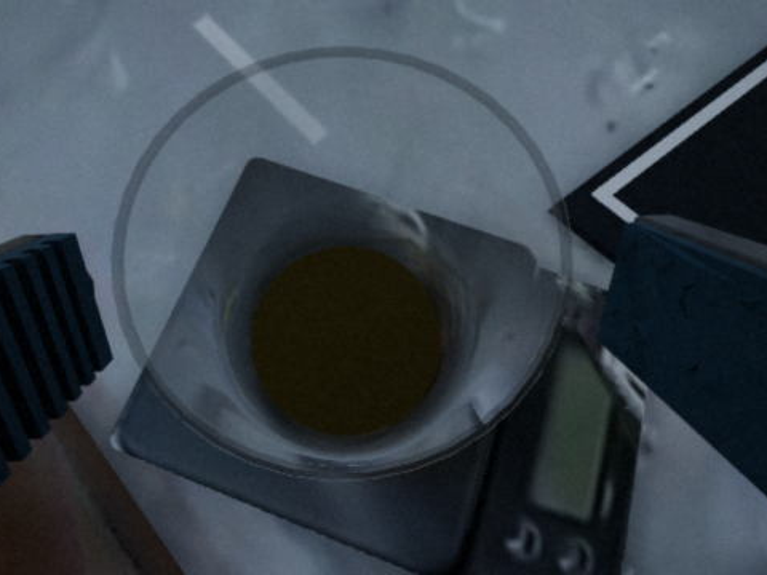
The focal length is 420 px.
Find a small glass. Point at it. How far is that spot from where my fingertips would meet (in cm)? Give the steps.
Where the fingertips would meet: pixel (349, 292), depth ≈ 7.2 cm
Small glass: pixel (357, 320), depth ≈ 14.6 cm
Forward = object depth − fingertip depth = 14.6 − 7.2 = 7.4 cm
Right of the fingertips ≈ 0.3 cm
Down from the fingertips ≈ 1.1 cm
Total distance = √(forward² + right² + down²) = √(7.4² + 0.3² + 1.1²) = 7.5 cm
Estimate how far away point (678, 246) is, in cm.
5.7
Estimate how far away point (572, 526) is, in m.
0.154
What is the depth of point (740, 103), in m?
0.209
